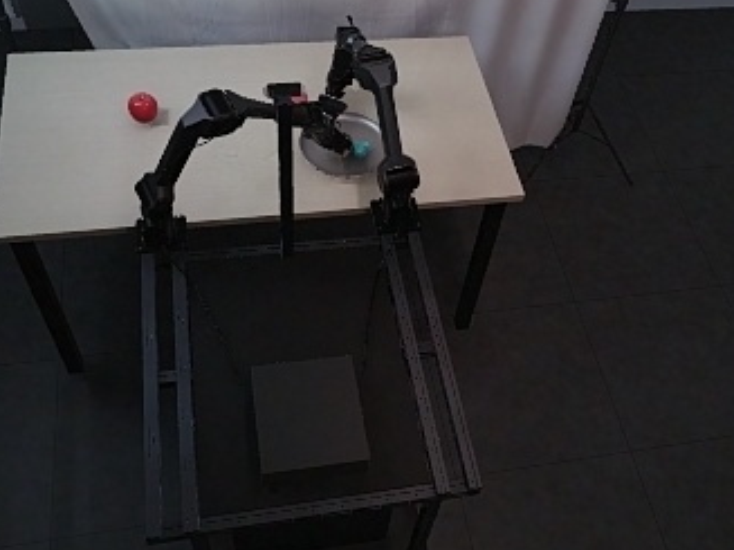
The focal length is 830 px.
Depth reading at the spot at pixel column 445, row 371? A rough figure will do.
=> 2.0 m.
Depth reading at the spot at pixel column 106, row 313? A rough figure will do.
=> 2.9 m.
Depth reading at the spot at pixel column 194, row 378? A rough figure will do.
=> 1.9 m.
